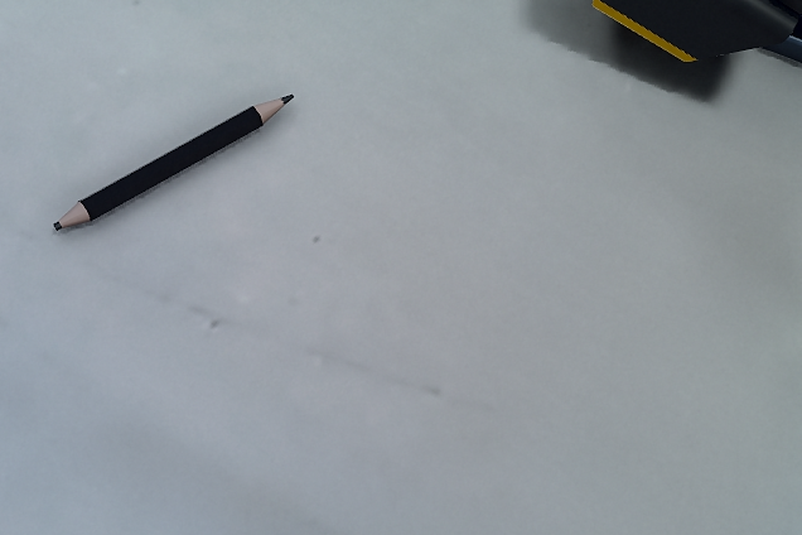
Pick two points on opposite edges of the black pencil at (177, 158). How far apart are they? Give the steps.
Actual size: about 8.1 cm
Endpoints: (54, 228), (293, 94)
Size in the image = sqrt((293 - 54)^2 + (228 - 94)^2) = 274 px
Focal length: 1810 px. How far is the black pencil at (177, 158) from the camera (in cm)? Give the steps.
Distance from the camera = focal length * actual size / size in the image = 1810 * 8.1 / 274 = 53.5 cm
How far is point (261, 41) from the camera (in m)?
0.55
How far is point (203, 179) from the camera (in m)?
0.53
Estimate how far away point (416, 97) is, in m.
0.54
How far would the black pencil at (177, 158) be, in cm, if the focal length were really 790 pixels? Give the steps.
Distance from the camera = focal length * actual size / size in the image = 790 * 8.1 / 274 = 23.4 cm
